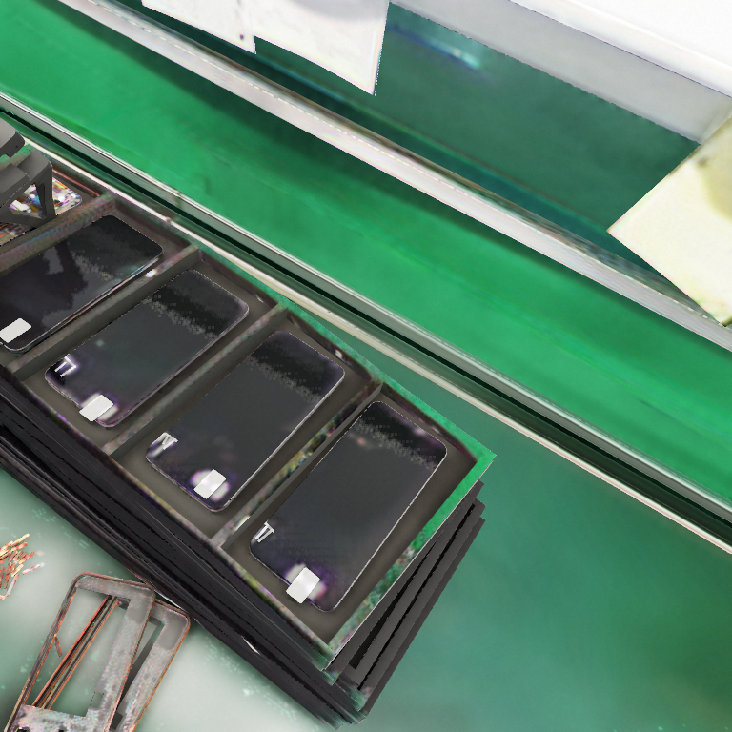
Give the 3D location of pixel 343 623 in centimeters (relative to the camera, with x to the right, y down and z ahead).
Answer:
(-1.5, 17.2, 40.4)

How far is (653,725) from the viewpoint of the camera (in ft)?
2.017

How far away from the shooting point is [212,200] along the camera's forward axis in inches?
36.80

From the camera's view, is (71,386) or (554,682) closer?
(71,386)

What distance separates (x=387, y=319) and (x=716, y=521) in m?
0.483

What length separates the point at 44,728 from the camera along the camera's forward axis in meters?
0.511

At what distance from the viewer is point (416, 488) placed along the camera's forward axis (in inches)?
18.25

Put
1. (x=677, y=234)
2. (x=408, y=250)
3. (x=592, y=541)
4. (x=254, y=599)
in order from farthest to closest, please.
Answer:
(x=408, y=250)
(x=592, y=541)
(x=677, y=234)
(x=254, y=599)

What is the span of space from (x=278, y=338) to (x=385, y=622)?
0.804 ft

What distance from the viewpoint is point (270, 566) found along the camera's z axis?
41.1 cm

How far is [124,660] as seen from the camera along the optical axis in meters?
0.550

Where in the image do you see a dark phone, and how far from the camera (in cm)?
(261, 412), 48.1 cm

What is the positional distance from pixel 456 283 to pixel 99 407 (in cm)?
47.7

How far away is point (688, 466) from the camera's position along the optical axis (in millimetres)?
791

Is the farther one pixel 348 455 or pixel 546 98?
pixel 546 98

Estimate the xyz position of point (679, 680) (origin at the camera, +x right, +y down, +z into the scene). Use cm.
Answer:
(33.3, 33.4, 64.6)

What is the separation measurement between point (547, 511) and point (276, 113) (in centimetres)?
55.9

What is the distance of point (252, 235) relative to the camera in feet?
2.800
